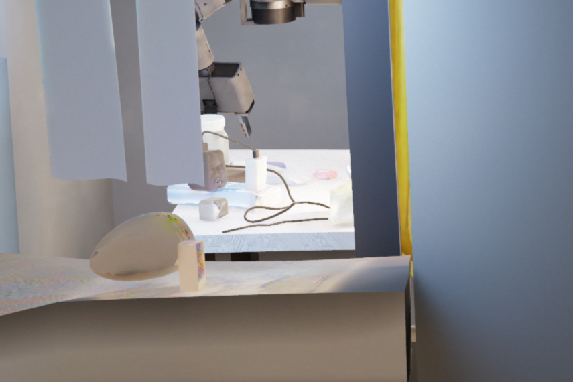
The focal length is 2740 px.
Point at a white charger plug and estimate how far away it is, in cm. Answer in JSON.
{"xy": [252, 181], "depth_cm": 461.3}
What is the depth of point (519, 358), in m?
4.21
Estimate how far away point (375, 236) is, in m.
4.28
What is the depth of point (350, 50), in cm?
422.7
